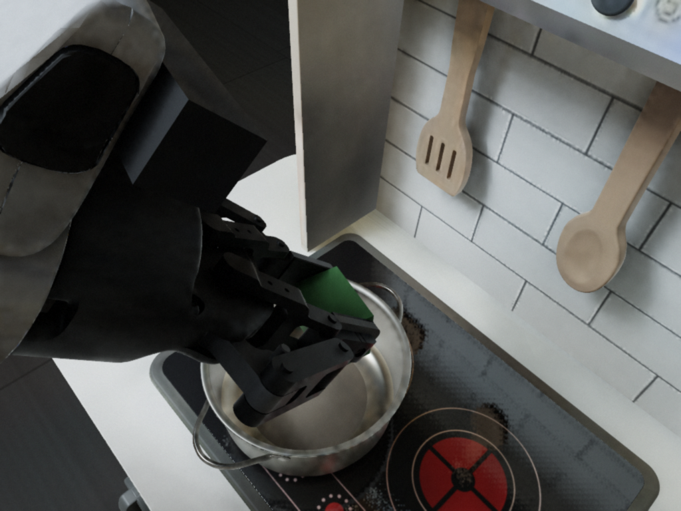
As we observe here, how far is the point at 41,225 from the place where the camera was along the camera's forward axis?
0.14 metres

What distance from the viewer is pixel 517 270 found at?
391 millimetres

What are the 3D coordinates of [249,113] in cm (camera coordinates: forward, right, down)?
(151.8, -24.8, -38.9)

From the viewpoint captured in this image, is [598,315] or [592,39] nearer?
[592,39]

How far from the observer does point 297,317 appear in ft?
0.77

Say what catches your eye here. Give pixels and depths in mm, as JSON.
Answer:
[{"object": "wooden slotted spatula", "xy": [440, 157], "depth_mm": 366}, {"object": "wooden spoon", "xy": [656, 128], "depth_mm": 237}]

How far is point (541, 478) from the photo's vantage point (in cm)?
33.2

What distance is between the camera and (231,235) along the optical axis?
0.24 m

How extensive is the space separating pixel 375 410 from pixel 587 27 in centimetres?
25.9

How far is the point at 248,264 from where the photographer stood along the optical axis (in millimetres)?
222

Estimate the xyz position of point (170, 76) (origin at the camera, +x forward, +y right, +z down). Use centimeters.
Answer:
(13.3, -4.1, -4.3)

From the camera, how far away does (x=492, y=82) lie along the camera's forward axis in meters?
0.33

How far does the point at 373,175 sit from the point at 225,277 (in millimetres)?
258

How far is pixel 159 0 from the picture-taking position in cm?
194.6

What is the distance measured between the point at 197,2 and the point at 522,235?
1.90 metres

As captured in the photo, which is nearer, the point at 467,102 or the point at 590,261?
the point at 590,261

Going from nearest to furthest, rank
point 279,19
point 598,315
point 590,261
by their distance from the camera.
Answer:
1. point 590,261
2. point 598,315
3. point 279,19

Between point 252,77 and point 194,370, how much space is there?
1409 mm
